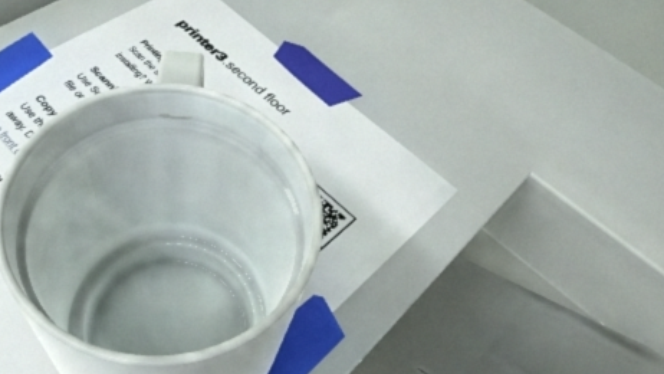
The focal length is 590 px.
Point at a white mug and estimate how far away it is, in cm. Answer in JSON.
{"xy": [222, 217], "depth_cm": 23.3}
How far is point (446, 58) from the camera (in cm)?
37.7
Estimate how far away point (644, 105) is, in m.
0.38
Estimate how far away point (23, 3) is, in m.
0.37
